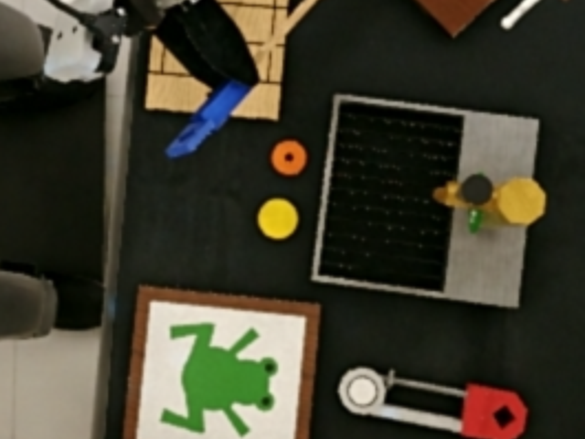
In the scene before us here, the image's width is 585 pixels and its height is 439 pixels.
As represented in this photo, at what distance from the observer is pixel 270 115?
106.1 cm

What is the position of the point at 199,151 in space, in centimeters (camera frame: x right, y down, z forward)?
(-7.3, -5.4, 106.6)

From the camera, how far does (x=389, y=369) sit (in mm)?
1066

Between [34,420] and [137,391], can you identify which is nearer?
[137,391]

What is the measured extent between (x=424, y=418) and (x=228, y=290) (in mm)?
178

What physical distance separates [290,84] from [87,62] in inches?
11.44

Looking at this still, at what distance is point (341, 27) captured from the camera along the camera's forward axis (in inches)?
42.23

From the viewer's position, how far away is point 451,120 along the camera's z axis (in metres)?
1.073

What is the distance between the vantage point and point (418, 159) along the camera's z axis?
1071mm

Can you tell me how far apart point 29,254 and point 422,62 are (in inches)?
34.45

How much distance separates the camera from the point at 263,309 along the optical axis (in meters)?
1.057

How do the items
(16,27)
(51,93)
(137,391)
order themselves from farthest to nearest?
(51,93) → (16,27) → (137,391)

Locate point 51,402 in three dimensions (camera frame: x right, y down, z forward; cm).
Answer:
(-32.0, 24.4, 180.4)

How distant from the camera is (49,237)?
180.4 cm

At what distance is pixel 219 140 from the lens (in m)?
1.067

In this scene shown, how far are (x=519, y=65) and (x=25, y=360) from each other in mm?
955

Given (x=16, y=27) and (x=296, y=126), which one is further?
(x=16, y=27)
